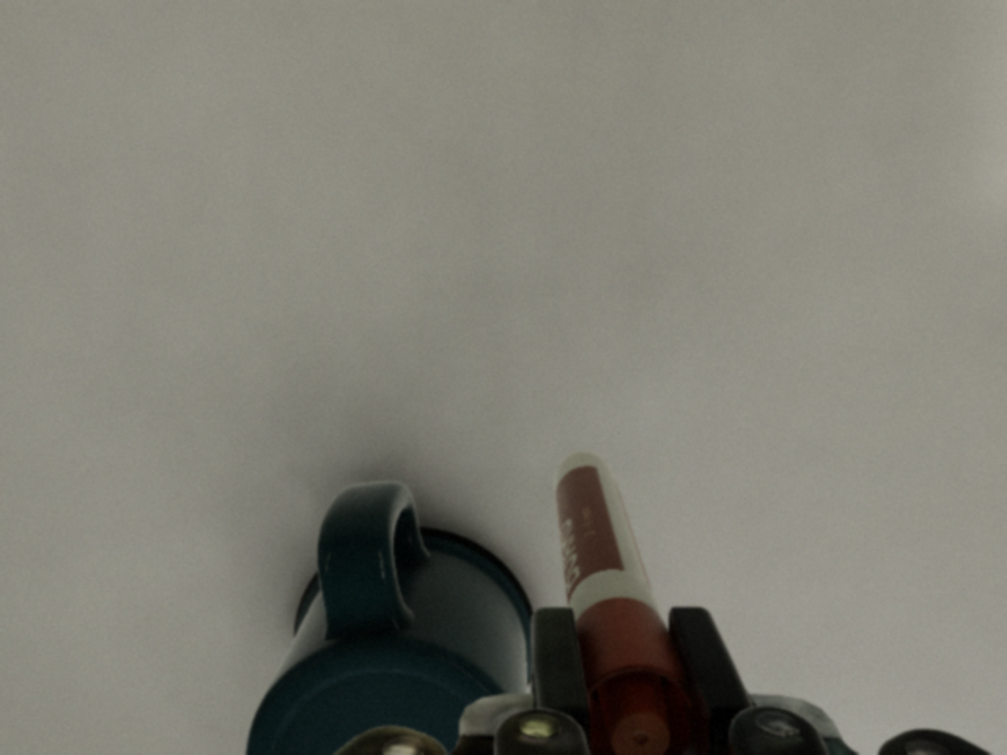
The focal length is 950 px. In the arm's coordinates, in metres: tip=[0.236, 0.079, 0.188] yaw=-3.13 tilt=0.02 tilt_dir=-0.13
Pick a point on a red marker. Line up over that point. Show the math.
Red marker: pixel (597, 541)
Where the gripper would land: (583, 486)
Offset right in the picture ≈ -0.002 m
Offset up in the picture ≈ 0.010 m (measured parallel to the ground, though from here the point appears below the landing spot)
Picture right, in the arm's axes = (cos(yaw), sin(yaw)) = (cos(-3.13), sin(-3.13)) = (-1.000, -0.012)
Picture up, in the arm's axes = (-sin(yaw), cos(yaw)) = (0.012, -1.000)
Move = offset right × picture right + offset up × picture up = -0.002 × (-1.000, -0.012) + 0.010 × (0.012, -1.000) = (0.002, -0.010) m
Goal = tip + move = (0.236, 0.079) + (0.002, -0.010) = (0.238, 0.069) m
Length of the move = √(0.002² + (-0.010)²) = 0.010 m
Lined up to begin with (within 0.02 m)? 0.010 < 0.02, so yes
